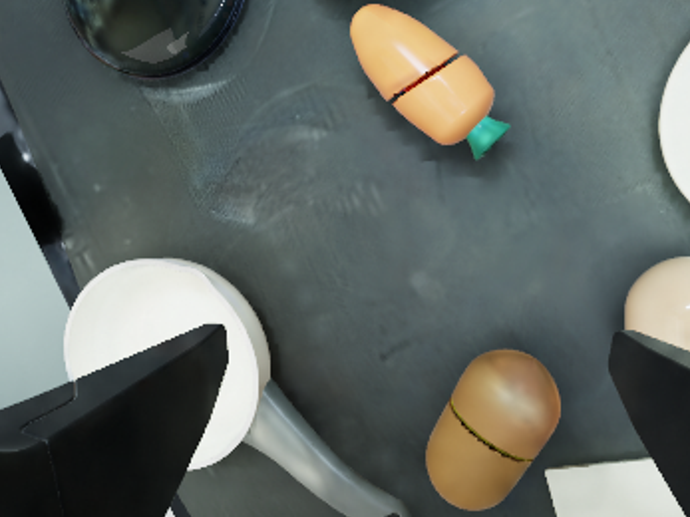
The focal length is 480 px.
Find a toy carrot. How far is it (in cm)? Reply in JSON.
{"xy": [450, 114], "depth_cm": 19.0}
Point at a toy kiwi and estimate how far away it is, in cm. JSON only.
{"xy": [517, 404], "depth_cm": 19.0}
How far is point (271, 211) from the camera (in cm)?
25.5
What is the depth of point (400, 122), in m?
0.229
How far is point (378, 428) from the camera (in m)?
0.256
